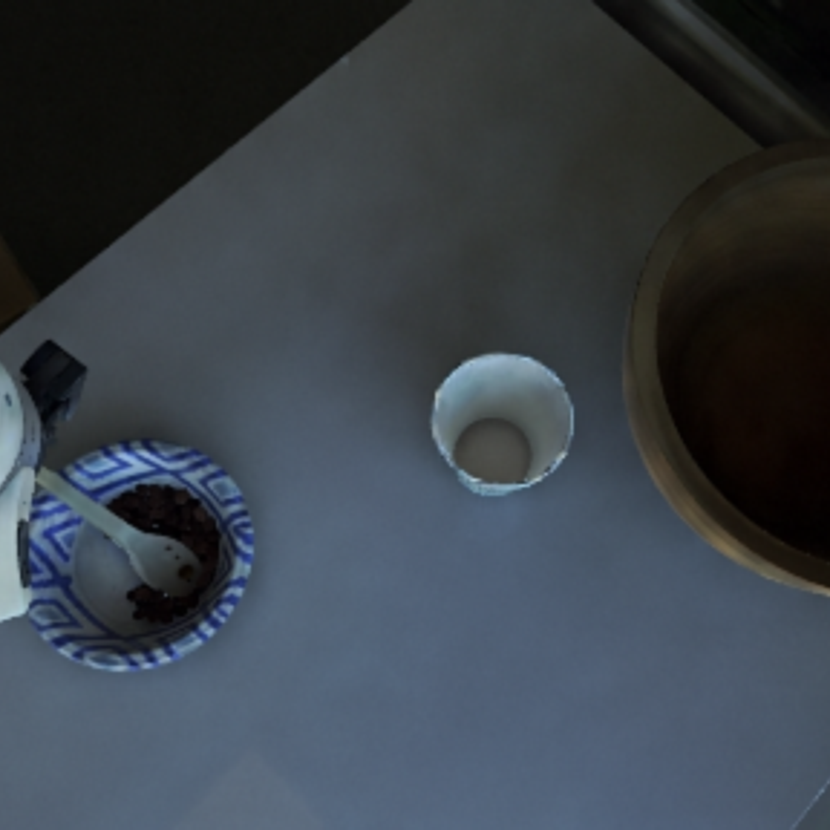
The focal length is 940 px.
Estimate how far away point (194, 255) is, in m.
0.72
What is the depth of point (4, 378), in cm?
39.4
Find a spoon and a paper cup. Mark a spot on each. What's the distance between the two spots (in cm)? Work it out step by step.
Spoon: at (157, 572), depth ~ 64.9 cm
Paper cup: at (517, 422), depth ~ 69.7 cm
Difference across the image ~ 26.9 cm
Depth difference = 69.7 - 64.9 = 4.8 cm
Total distance = sqrt(difference across the image**2 + depth difference**2) = sqrt(26.9**2 + 4.8**2) = 27.3 cm
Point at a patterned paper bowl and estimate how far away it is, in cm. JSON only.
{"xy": [90, 629], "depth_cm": 62.4}
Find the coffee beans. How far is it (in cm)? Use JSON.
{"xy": [168, 502], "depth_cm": 66.0}
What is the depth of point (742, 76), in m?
0.82
